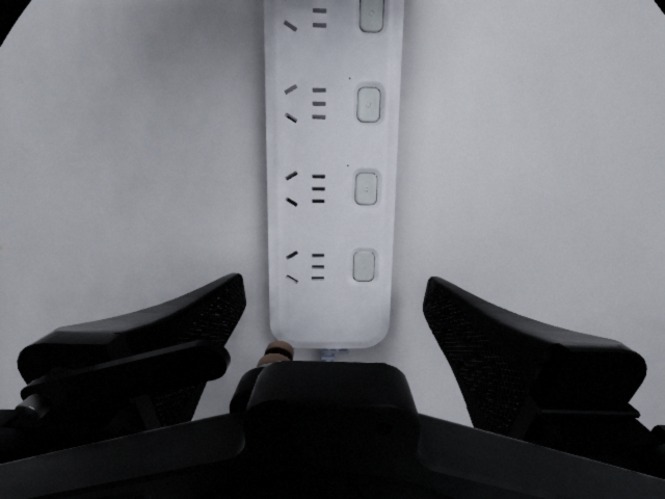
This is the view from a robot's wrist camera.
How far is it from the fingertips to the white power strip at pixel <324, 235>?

3.0 centimeters

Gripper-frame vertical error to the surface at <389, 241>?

Up: 2.4 centimeters

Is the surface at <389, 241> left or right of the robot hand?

Right

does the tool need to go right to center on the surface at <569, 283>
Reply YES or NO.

YES

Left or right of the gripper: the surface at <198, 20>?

Left

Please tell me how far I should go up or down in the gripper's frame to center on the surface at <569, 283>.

Down: 1.4 centimeters

